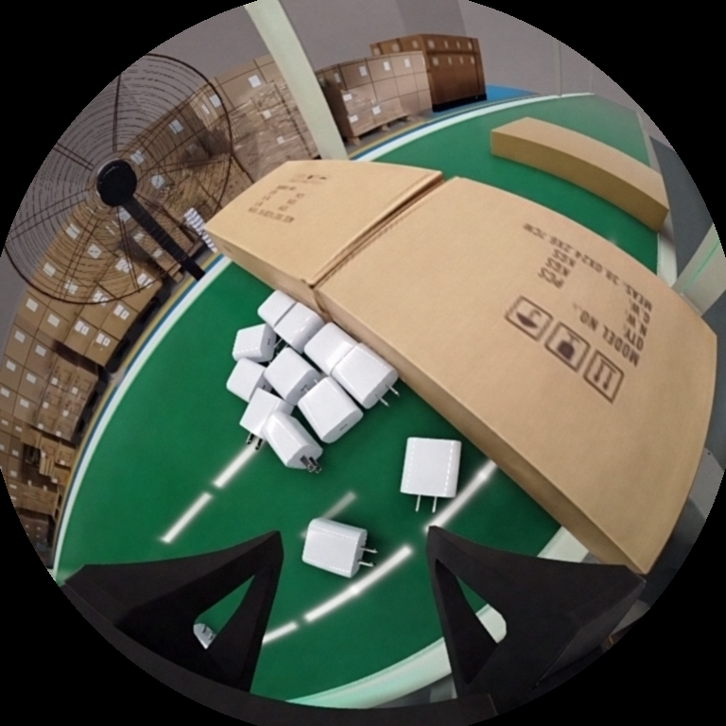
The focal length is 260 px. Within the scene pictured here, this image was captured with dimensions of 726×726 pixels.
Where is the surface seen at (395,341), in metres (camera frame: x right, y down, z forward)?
(0.023, -0.015, 0.186)

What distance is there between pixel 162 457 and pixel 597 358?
1.665 feet

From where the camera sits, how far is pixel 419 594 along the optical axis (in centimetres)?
15.2

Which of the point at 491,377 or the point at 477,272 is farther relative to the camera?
the point at 477,272

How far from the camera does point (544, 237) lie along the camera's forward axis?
0.609ft

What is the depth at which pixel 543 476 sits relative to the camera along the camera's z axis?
0.397 ft

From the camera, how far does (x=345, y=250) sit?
0.24 m

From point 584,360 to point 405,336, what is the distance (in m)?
0.14

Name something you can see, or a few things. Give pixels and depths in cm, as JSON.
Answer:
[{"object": "white charger plug", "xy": [422, 475], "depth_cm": 17.4}, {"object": "brown cardboard box", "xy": [567, 322], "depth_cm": 14.9}, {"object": "shut box", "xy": [537, 141], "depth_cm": 28.4}]

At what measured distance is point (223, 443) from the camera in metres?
0.27

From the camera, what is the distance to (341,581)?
0.17 m

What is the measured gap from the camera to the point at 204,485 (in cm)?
24.8

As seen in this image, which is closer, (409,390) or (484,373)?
(484,373)

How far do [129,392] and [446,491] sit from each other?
58.2 cm

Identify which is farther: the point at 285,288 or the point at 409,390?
the point at 285,288

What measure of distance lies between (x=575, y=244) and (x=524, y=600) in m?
0.28

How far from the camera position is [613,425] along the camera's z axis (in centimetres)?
11.1

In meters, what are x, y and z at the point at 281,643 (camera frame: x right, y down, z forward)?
(-0.085, 0.290, 0.146)
